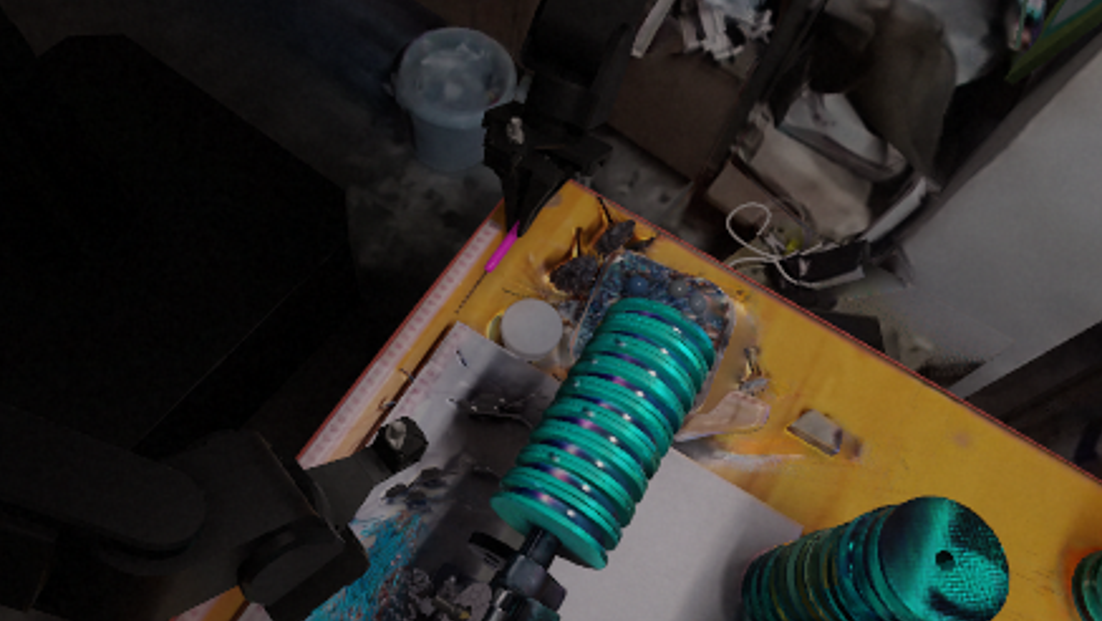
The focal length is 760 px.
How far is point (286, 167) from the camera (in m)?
1.19
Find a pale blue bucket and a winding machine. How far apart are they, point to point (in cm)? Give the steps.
Pale blue bucket: pixel (467, 82), depth ≈ 144.0 cm
Winding machine: pixel (556, 503), depth ≈ 40.7 cm
Offset across the image ≈ 64.5 cm
Depth offset = 144.0 − 40.7 = 103.3 cm
Straight-line distance = √(offset across the image² + depth offset²) = √(64.5² + 103.3²) = 121.8 cm
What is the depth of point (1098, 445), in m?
1.24
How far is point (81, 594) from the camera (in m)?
0.33
